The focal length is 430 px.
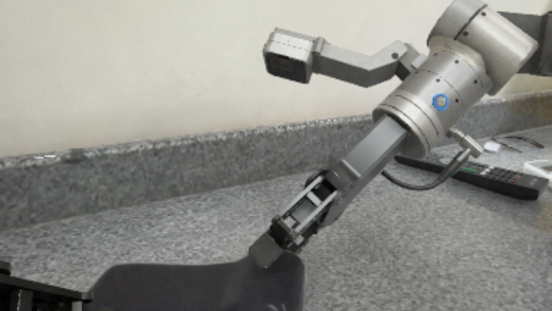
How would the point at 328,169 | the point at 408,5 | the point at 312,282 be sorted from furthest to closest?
the point at 408,5 > the point at 312,282 > the point at 328,169

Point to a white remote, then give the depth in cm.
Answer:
[546, 167], 59.8 cm

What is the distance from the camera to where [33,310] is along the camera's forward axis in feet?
0.545

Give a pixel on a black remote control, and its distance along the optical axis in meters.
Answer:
(528, 190), 0.515 meters

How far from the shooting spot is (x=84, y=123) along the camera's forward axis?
1.601 ft

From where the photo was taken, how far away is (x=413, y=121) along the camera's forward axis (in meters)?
0.319

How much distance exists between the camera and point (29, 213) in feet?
1.564

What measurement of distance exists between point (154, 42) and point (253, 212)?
0.222m

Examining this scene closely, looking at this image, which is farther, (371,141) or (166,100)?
(166,100)

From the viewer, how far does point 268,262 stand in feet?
0.940

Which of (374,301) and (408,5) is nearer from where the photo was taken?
(374,301)

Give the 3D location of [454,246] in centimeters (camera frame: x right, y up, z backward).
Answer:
(18.9, -9.7, -43.6)

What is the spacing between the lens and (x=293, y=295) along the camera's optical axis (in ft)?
0.953

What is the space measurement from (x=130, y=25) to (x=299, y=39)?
0.213 metres

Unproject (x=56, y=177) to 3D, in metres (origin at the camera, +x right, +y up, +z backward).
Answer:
(-0.232, -0.024, -0.477)

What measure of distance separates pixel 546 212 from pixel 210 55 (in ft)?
1.504

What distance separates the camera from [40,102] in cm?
46.4

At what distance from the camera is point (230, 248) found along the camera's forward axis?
0.436 m

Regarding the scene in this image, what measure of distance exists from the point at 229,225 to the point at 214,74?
18.7cm
